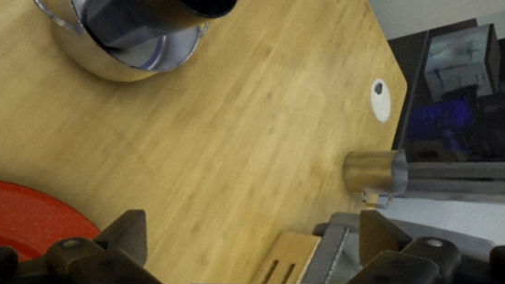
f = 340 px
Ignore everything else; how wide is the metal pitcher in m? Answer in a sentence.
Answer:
The width across the metal pitcher works out to 0.107 metres.
